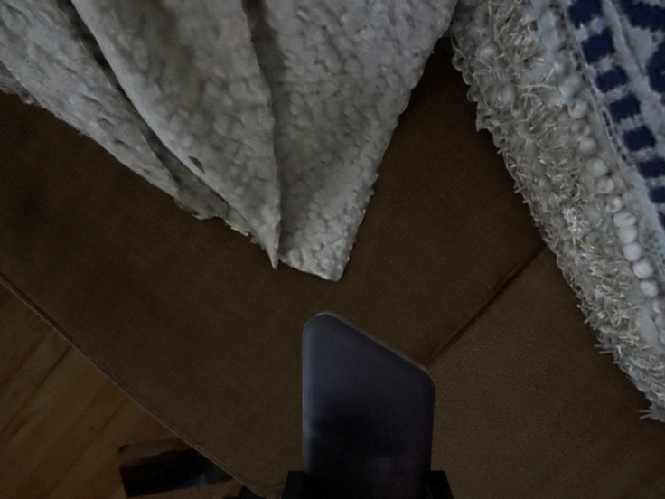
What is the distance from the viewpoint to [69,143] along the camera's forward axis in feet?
1.35

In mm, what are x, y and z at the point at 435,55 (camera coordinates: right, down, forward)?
(93, -171, 386)

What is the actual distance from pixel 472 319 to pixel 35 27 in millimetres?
366

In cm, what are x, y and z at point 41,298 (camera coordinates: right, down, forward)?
(-27.6, 4.8, 43.9)

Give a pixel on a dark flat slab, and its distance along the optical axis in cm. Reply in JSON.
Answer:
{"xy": [349, 391], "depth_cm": 15.7}

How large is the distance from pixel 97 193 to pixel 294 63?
226 millimetres

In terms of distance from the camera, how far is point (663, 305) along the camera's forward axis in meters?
0.30

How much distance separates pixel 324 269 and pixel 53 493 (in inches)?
37.85

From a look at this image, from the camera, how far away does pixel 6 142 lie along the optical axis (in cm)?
41.9

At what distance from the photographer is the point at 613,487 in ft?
1.26

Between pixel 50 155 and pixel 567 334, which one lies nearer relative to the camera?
pixel 567 334

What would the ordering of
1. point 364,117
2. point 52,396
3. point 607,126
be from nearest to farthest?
1. point 607,126
2. point 364,117
3. point 52,396

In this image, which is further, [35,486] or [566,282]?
[35,486]

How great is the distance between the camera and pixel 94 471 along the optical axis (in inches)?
37.44

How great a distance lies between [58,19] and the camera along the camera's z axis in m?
0.24

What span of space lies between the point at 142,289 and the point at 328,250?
0.587 ft

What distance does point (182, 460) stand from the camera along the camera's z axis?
816mm

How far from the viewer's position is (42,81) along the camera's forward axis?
271mm
